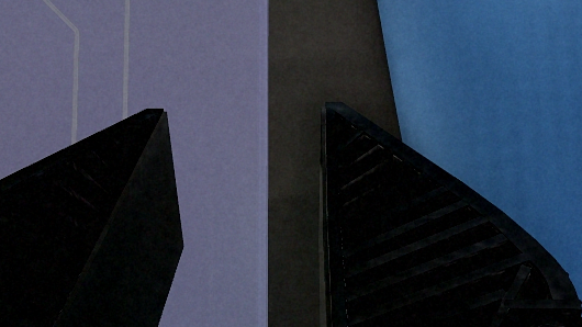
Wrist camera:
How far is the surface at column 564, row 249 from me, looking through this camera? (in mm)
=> It's 110 mm away.
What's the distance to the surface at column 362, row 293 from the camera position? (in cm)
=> 6.4 cm or so.
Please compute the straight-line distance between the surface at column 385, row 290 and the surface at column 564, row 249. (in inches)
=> ~2.3 in
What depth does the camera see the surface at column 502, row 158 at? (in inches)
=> It's roughly 4.4 in from the lens.
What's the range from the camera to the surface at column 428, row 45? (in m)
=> Roughly 0.117 m.
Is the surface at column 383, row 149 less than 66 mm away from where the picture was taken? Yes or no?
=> No.
